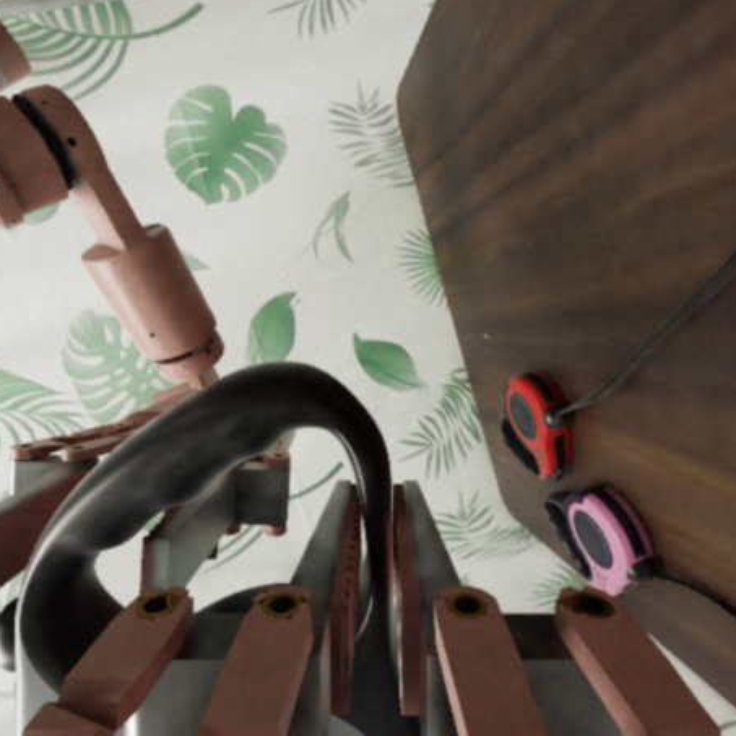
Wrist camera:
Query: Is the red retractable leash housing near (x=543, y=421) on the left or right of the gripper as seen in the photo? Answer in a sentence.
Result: Measured against the claw, the red retractable leash housing near (x=543, y=421) lies right.
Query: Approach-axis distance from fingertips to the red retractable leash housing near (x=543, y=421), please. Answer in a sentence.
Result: The approach-axis offset between the TCP and the red retractable leash housing near (x=543, y=421) is 27.8 cm.
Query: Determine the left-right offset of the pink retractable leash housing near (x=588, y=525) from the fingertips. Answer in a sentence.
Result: In the left-right direction, the pink retractable leash housing near (x=588, y=525) is displaced from the claw by 17.5 cm to the right.
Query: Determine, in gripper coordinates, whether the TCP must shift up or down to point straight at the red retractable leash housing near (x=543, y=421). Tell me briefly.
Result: Go down.
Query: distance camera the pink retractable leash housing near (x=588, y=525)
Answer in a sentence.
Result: The z-distance from the camera to the pink retractable leash housing near (x=588, y=525) is 38.4 cm.
